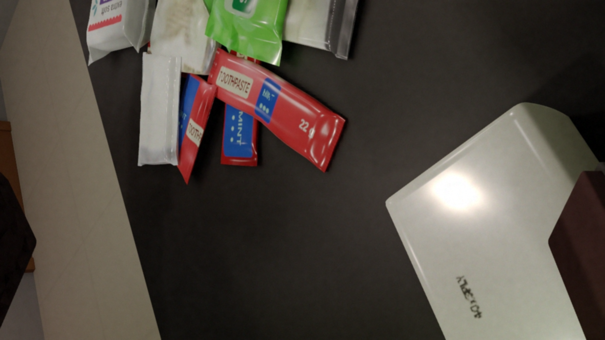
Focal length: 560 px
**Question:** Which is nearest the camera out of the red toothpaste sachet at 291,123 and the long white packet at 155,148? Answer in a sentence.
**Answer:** The red toothpaste sachet is nearer.

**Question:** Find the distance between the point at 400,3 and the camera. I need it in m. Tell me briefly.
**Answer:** Maybe 0.332 m.

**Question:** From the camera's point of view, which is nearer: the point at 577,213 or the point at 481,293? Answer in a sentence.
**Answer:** That would be the point at 577,213.

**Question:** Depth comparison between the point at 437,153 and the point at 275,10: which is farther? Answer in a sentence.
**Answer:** The farther one is the point at 275,10.

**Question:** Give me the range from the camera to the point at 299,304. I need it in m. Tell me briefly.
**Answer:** Around 0.381 m.

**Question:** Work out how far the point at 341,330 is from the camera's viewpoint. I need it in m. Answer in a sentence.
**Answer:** It's roughly 0.352 m from the lens.

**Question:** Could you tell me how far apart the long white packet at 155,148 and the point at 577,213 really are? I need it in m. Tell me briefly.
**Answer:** Approximately 0.447 m.

